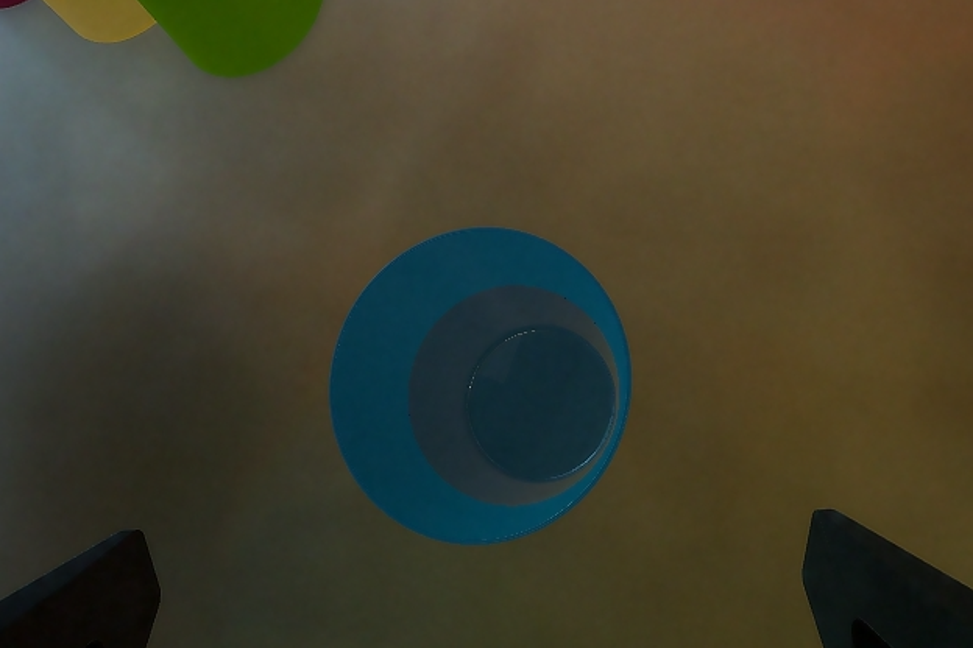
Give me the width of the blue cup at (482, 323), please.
~8.8 cm.
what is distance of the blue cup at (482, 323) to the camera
~22.1 cm.
